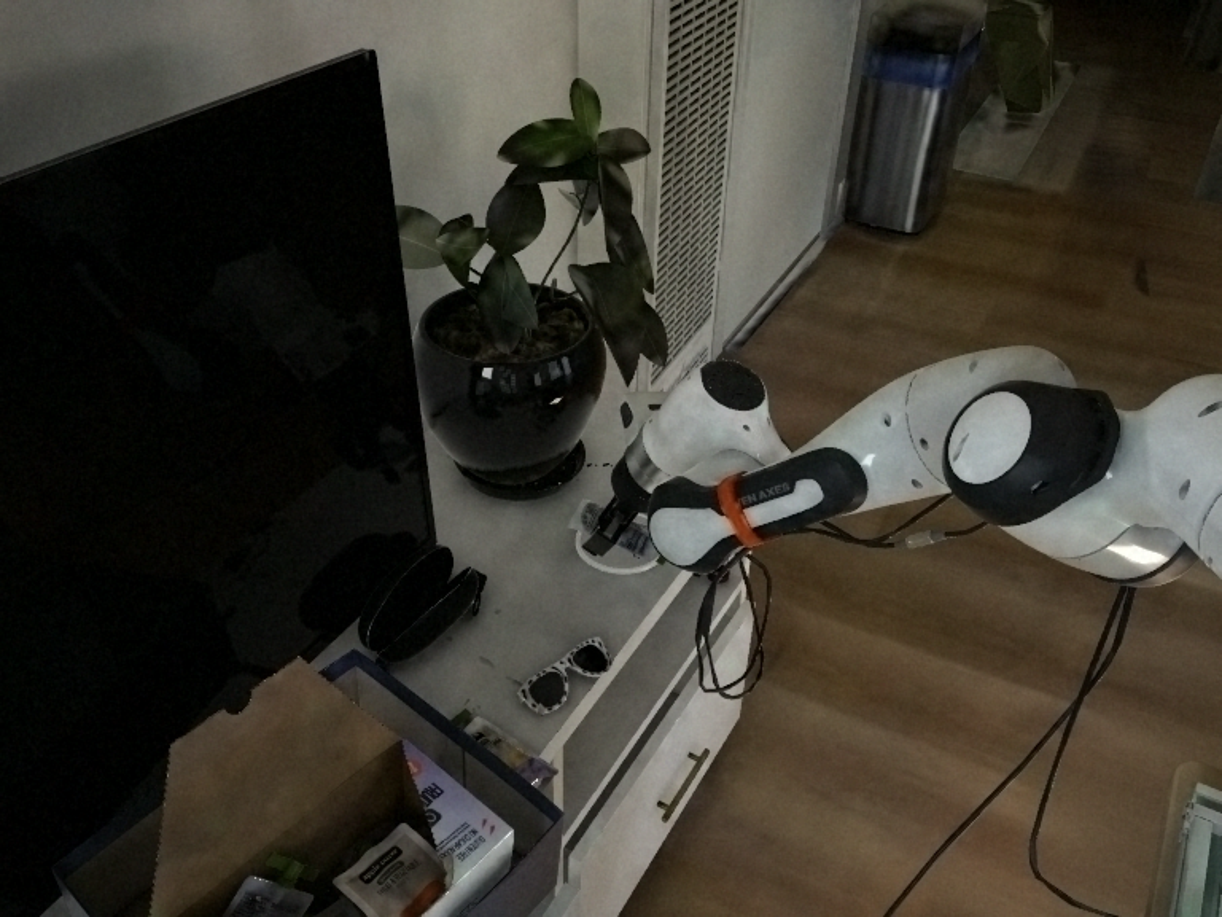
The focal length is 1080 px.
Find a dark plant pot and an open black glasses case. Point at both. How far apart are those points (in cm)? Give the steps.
Dark plant pot: pixel (509, 409), depth ≈ 131.0 cm
Open black glasses case: pixel (389, 624), depth ≈ 123.1 cm
Gap across the image ≈ 28.0 cm
Depth gap = 131.0 - 123.1 = 7.9 cm
Total distance = √(gap across the image² + depth gap²) = √(28.0² + 7.9²) = 29.1 cm
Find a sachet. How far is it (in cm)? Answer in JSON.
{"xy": [280, 898], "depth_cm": 88.3}
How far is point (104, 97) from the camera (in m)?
0.997
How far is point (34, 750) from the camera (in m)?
0.858
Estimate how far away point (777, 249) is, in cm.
313.0
